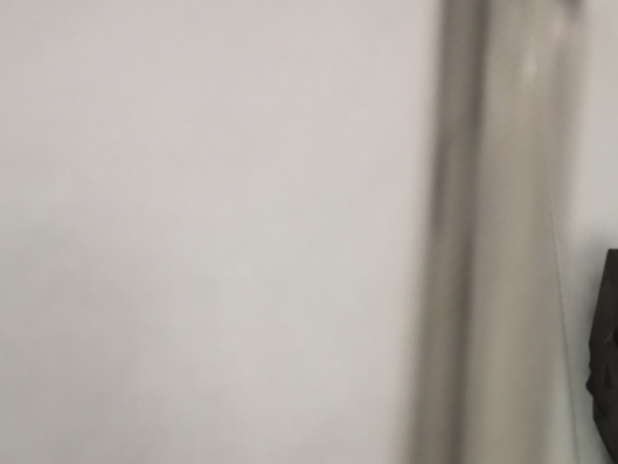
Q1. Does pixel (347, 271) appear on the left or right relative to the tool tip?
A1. right

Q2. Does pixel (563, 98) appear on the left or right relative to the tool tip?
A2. right

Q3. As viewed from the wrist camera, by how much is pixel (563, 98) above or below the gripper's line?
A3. up 2.0 cm

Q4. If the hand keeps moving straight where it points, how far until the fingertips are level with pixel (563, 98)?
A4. 2.7 cm

